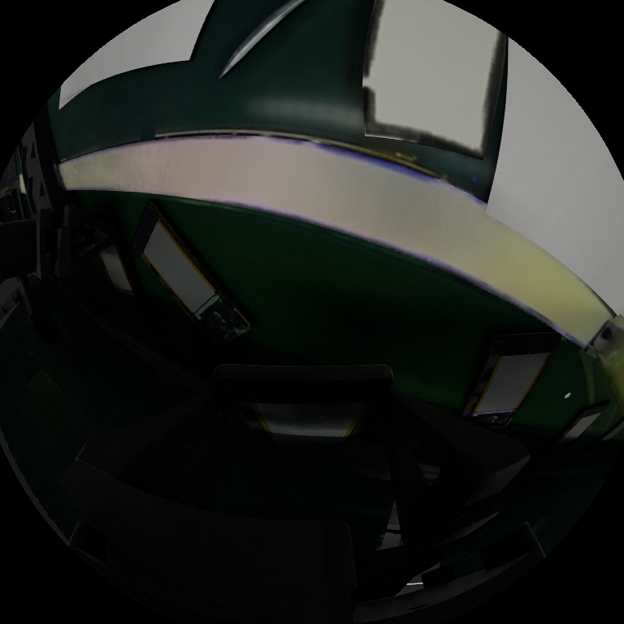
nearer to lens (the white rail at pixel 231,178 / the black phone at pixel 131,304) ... the white rail
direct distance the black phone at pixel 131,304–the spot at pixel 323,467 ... 37 cm
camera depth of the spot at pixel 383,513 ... 26 cm
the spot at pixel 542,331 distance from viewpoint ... 12 cm
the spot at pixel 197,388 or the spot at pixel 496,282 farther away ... the spot at pixel 197,388
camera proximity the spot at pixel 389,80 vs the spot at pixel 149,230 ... the spot at pixel 389,80
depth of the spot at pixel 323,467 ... 30 cm
